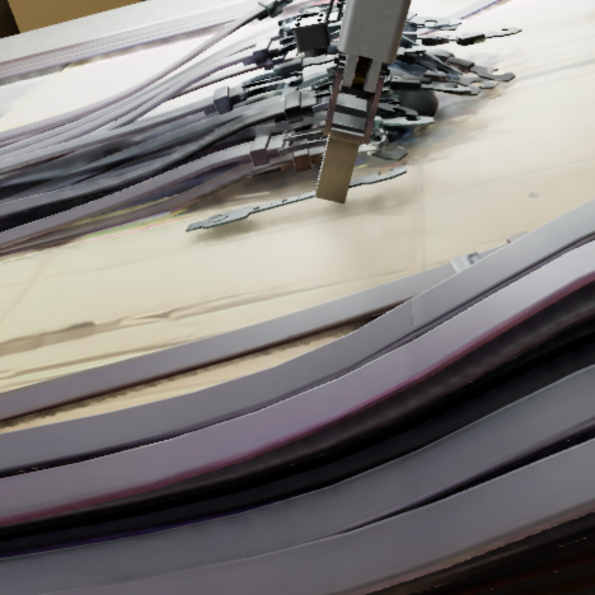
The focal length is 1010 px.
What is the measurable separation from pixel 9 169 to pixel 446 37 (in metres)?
0.430

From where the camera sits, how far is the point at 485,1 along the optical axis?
126.2 cm

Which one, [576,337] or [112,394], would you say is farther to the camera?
[112,394]

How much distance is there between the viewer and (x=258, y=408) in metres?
0.446

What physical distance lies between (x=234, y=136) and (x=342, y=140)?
0.631ft

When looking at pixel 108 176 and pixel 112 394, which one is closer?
pixel 112 394

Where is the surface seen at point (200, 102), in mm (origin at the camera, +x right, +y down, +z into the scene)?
(-86, -172, 895)

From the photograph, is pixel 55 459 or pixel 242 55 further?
pixel 242 55

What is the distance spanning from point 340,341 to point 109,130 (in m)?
0.526

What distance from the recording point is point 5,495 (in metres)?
0.454

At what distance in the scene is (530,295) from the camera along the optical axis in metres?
0.383

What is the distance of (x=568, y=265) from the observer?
0.385 m

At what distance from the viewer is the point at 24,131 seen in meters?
1.054

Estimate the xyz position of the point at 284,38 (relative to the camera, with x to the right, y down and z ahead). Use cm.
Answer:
(-1.2, -22.7, 88.9)

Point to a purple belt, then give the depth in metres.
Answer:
(106, 482), 0.436 metres

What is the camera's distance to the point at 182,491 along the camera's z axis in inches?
16.72

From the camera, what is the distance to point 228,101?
0.871 m

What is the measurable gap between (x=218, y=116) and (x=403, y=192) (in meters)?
0.243
